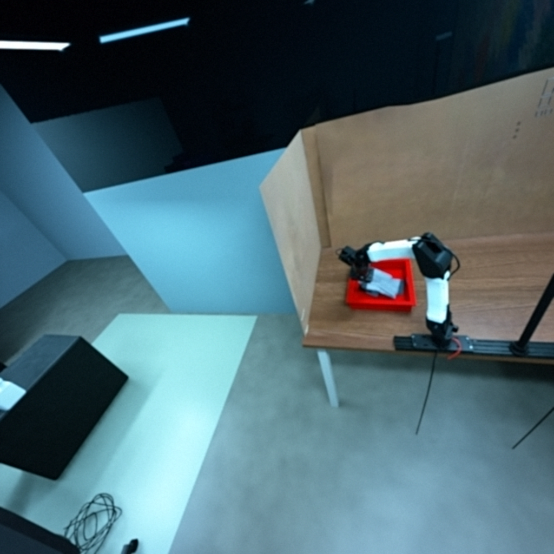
Operator: What's the distance to the folded cloth located at <393, 286> from the camera position (m)?
Robot: I'd estimate 1.25 m.
Operator: What's the range from the camera to the spot at pixel <438, 80> (m)?
Robot: 1.09 m or so.
Operator: What's the depth of the spot at pixel <509, 451> in this frame (m)?
Robot: About 1.27 m.
Operator: Measure the straight-line distance from the spot at pixel <519, 540> to the folded cloth located at <393, 286>. Use m.
Robot: About 1.18 m apart.
Operator: From the camera, how far is the spot at pixel <519, 540> (m)?
Robot: The spot at pixel <519, 540> sits about 1.05 m away.
